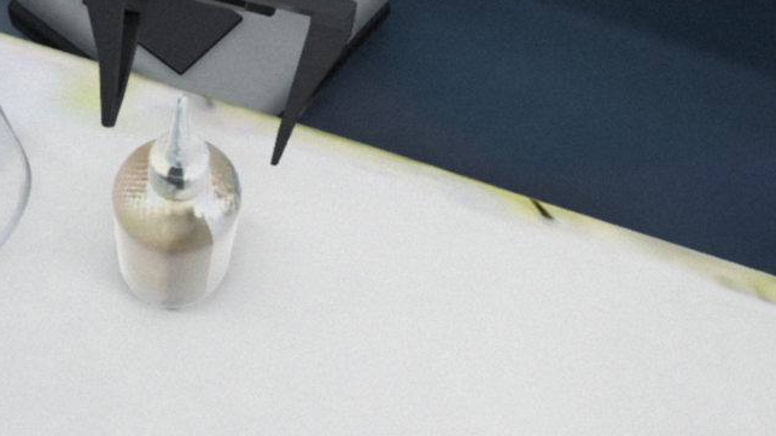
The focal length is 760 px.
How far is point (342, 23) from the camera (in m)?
0.350
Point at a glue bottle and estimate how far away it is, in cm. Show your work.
Pixel: (174, 236)
Edges: (114, 222), (237, 222)
Size in pixels = 237 - 114 = 123 px
Real size ~ 5.6 cm
Distance from the camera = focal length * real size / size in pixels = 760 * 5.6 / 123 = 34.6 cm
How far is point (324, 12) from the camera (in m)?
0.349
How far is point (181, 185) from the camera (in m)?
0.326
